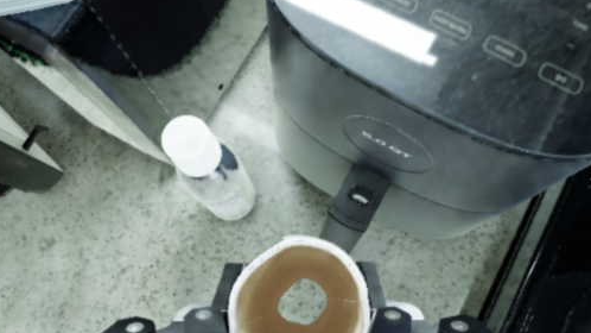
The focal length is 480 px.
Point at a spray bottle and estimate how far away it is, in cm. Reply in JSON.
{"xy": [228, 199], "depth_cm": 42.7}
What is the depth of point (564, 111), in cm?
24.9
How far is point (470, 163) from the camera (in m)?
0.284
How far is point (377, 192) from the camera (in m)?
0.376
